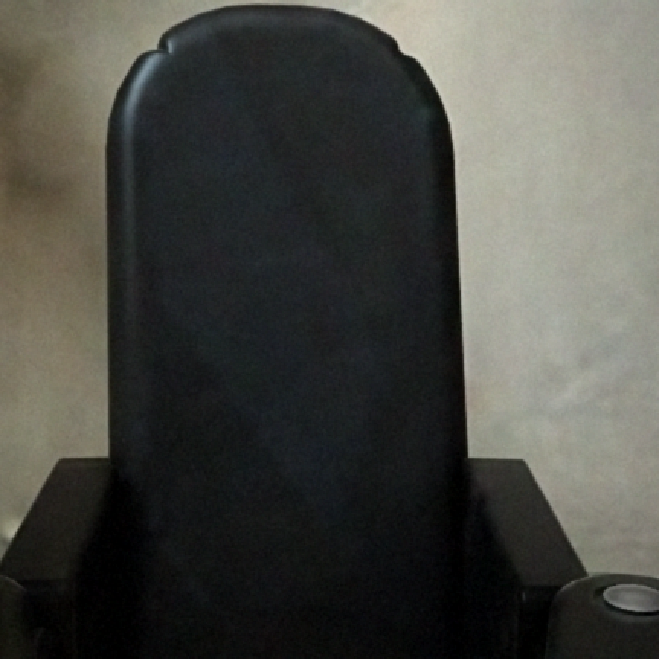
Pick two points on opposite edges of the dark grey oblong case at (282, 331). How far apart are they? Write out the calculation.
Actual span ~ 3.7 cm
Edge pixels: (106, 333), (462, 329)
Apparent span = sqrt((462 - 106)**2 + (333 - 329)**2) = 356 px
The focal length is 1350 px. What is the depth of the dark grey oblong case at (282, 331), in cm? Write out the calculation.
Depth = focal length * actual span / apparent span = 1350 * 3.7 / 356 = 14.0 cm
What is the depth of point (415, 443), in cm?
14.0
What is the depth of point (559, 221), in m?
0.28
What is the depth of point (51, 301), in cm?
35.8
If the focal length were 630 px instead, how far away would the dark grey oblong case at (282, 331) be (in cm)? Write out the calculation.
Depth = focal length * actual span / apparent span = 630 * 3.7 / 356 = 6.5 cm
